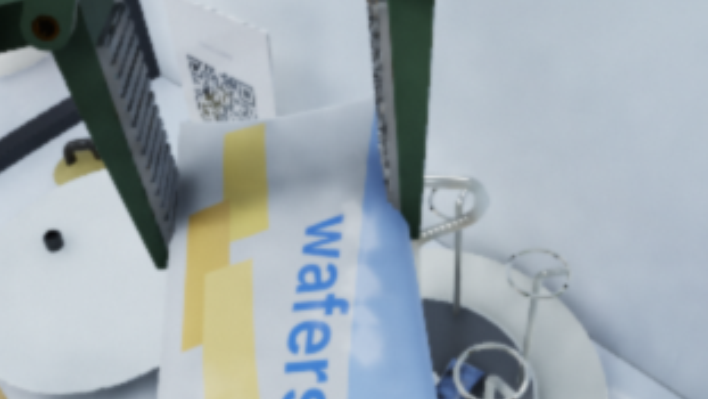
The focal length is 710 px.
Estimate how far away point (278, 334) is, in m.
0.152
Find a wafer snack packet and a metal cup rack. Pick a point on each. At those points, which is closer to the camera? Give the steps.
Wafer snack packet: at (310, 334), depth ≈ 15.2 cm
Metal cup rack: at (497, 397), depth ≈ 48.3 cm
Comparison: 15.2 < 48.3
Answer: wafer snack packet
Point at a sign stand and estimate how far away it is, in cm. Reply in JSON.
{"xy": [228, 71], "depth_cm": 58.3}
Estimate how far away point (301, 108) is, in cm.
66.4
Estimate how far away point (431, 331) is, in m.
0.527
